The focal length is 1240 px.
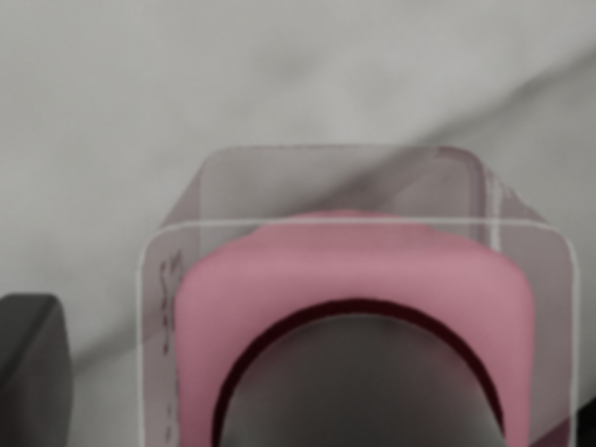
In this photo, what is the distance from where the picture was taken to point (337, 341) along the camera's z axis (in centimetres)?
7.0

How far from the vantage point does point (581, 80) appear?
116mm

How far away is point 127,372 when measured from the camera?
0.124 metres

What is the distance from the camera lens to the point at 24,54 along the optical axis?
0.390ft

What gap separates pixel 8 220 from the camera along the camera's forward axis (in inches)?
4.71

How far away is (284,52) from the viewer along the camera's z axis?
0.117 m

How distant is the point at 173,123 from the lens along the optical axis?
0.385 feet

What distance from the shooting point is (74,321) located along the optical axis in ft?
0.394

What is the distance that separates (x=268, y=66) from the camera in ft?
0.384
